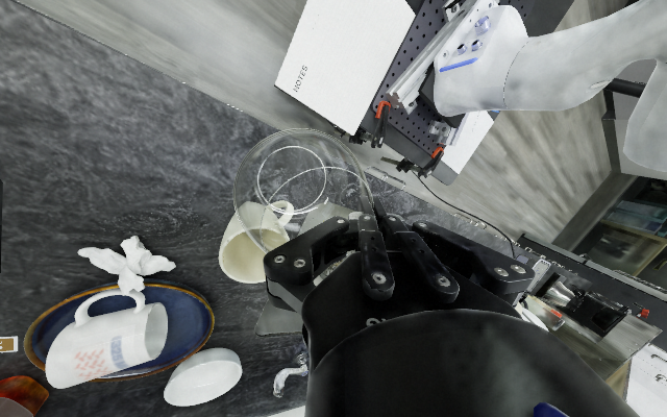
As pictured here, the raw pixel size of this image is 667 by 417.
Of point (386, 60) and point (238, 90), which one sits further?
point (238, 90)

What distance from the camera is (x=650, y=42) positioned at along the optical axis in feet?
0.699

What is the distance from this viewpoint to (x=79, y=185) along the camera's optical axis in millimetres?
245

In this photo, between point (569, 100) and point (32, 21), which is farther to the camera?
point (569, 100)

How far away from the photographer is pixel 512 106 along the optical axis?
0.358 metres

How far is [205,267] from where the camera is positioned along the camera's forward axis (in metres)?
0.356

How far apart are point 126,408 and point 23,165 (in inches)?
18.51

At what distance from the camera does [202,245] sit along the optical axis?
337mm

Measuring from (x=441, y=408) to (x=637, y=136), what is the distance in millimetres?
457

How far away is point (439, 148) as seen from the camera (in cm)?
59.3

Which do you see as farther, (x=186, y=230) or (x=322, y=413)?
(x=186, y=230)

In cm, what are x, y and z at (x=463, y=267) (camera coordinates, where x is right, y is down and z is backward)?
(7.8, 3.5, -11.7)

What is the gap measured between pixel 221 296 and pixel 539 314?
5.489 feet

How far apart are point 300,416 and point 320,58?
83.7 centimetres

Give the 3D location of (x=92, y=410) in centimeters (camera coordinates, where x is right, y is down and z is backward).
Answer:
(-44.8, 37.4, -36.1)

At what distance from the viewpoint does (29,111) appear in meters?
0.207

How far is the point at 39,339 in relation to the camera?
278mm
